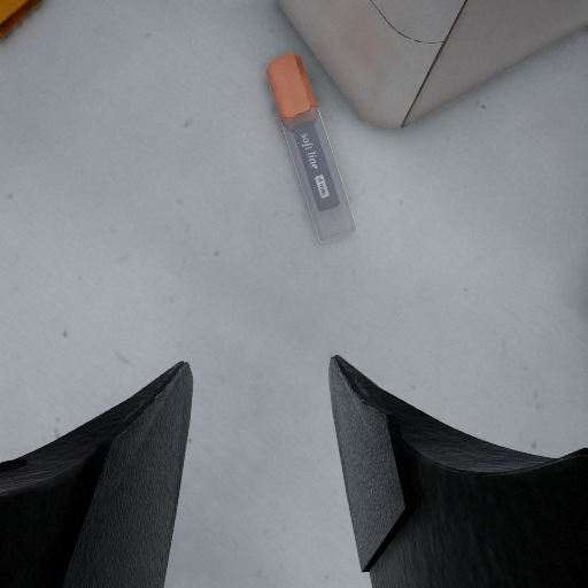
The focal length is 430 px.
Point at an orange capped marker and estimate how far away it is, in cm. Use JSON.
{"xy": [316, 145], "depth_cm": 25.8}
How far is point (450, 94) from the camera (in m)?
0.27
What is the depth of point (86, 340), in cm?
25.2
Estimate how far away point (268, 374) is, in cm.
25.2
